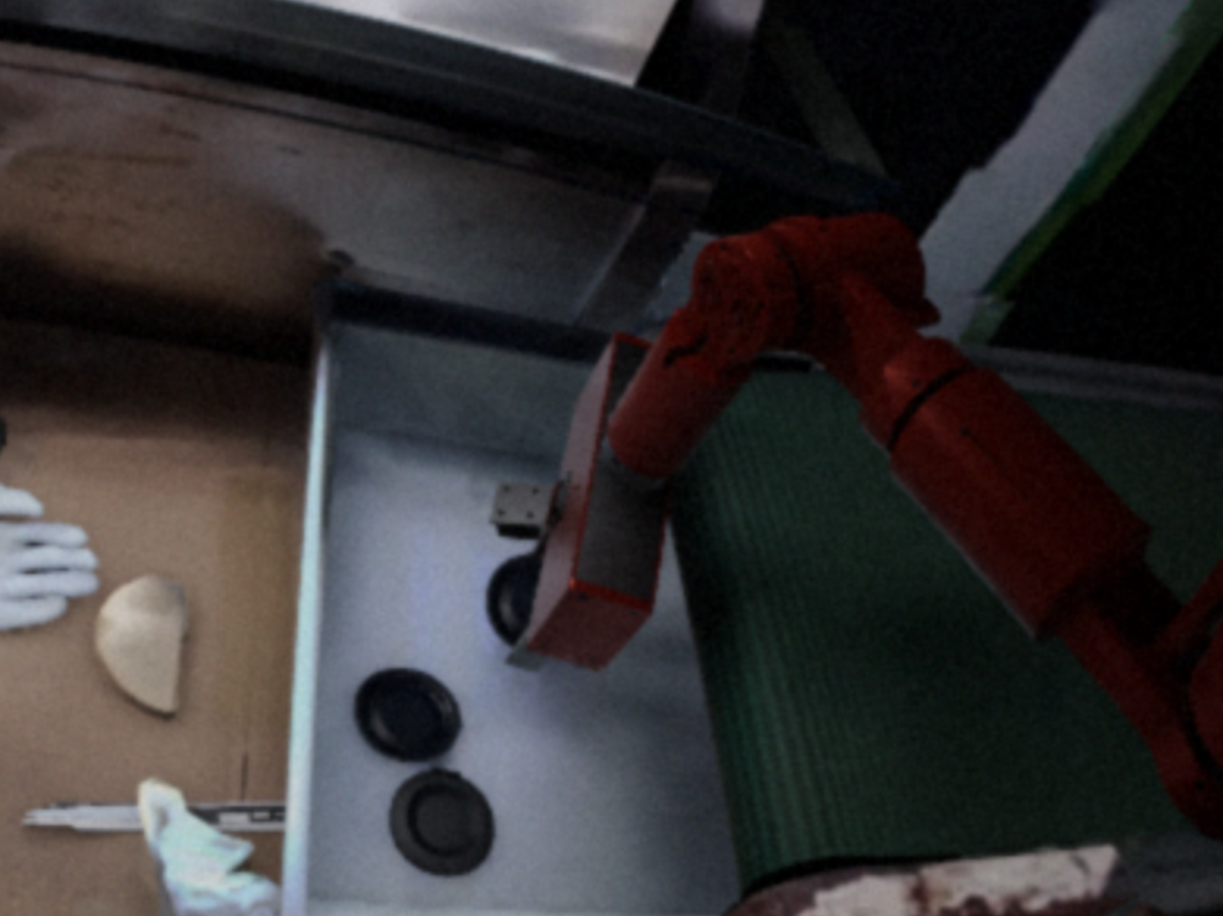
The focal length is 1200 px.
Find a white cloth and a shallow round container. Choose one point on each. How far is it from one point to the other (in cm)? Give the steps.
White cloth: pixel (205, 901), depth ≈ 58.9 cm
Shallow round container: pixel (431, 820), depth ≈ 69.7 cm
Difference in the image plane ≈ 11.6 cm
Depth difference = 69.7 − 58.9 = 10.8 cm
Straight-line distance = √(difference in the image plane² + depth difference²) = √(11.6² + 10.8²) = 15.8 cm
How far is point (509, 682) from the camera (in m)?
0.774
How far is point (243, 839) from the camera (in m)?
0.661
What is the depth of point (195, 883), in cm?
59.6
